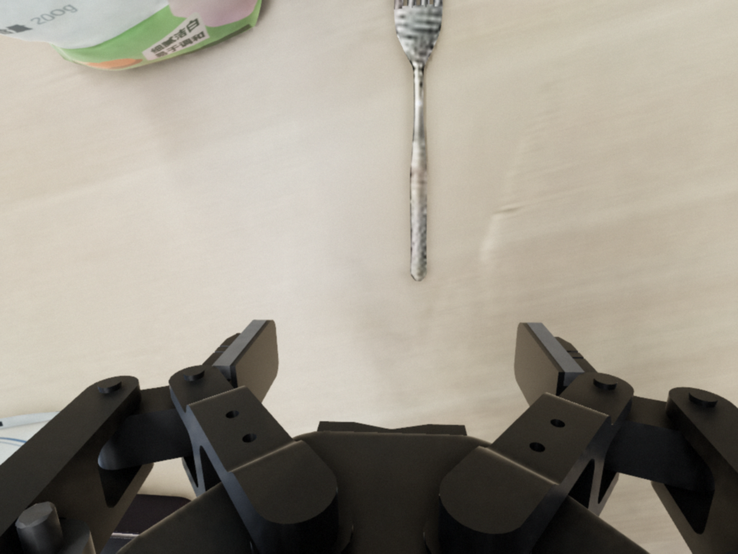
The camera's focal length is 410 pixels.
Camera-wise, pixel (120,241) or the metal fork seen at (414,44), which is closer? metal fork seen at (414,44)
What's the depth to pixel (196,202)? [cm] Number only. 23.9
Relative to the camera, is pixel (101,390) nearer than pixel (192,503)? Nope.
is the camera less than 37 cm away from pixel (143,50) Yep.
